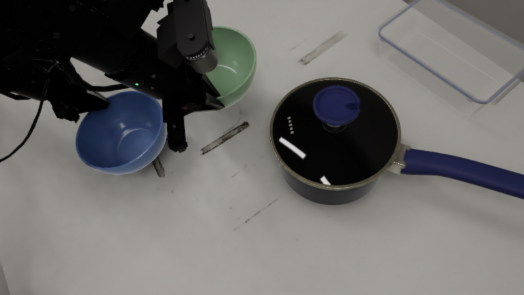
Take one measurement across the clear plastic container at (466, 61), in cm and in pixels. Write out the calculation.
Actual size ~ 20.8 cm
Opposite edges: (396, 11), (509, 92)
Size in the image = sqrt((509 - 396)**2 + (92 - 11)**2) = 139 px
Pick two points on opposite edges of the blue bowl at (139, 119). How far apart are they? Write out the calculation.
Actual size ~ 13.4 cm
Opposite edges: (86, 164), (160, 104)
Size in the image = sqrt((160 - 86)**2 + (164 - 104)**2) = 95 px
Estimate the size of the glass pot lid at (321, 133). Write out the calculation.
Actual size ~ 16.7 cm
Opposite edges: (268, 133), (401, 133)
Size in the image = 401 - 268 = 133 px
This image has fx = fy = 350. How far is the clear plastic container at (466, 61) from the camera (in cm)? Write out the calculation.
Distance from the camera = focal length * actual size / size in the image = 350 * 20.8 / 139 = 52.4 cm
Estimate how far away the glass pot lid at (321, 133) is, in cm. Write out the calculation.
Distance from the camera = focal length * actual size / size in the image = 350 * 16.7 / 133 = 43.9 cm
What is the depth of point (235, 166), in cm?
54.1
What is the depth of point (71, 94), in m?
0.458
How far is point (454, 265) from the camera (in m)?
0.441
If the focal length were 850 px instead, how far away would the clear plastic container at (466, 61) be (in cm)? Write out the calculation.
Distance from the camera = focal length * actual size / size in the image = 850 * 20.8 / 139 = 127.2 cm
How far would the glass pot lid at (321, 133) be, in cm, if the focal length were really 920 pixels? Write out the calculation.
Distance from the camera = focal length * actual size / size in the image = 920 * 16.7 / 133 = 115.5 cm
